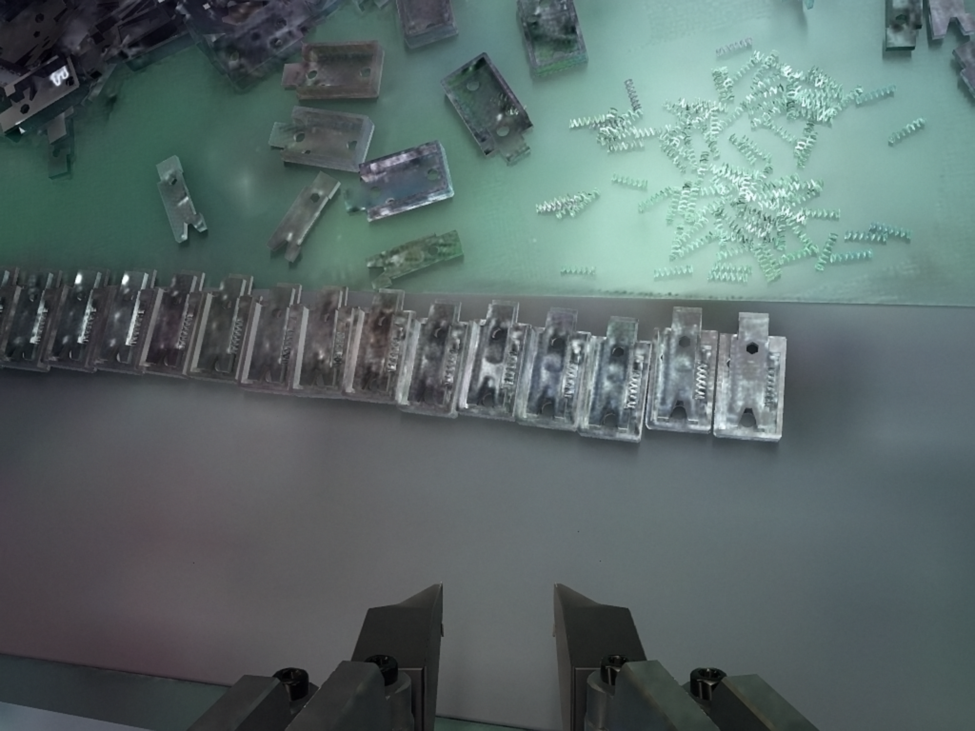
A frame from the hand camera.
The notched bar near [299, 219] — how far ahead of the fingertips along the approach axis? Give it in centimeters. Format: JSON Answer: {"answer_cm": 11.6}
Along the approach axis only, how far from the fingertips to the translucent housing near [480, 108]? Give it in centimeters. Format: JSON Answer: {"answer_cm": 11.7}
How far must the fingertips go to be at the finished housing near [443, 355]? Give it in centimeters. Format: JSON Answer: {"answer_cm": 9.8}
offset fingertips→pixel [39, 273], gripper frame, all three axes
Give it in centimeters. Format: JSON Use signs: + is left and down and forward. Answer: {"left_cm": 16.3, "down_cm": -7.3, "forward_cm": 12.9}
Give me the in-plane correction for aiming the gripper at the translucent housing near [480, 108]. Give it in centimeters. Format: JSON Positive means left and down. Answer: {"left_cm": 0.4, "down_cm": -12.9}
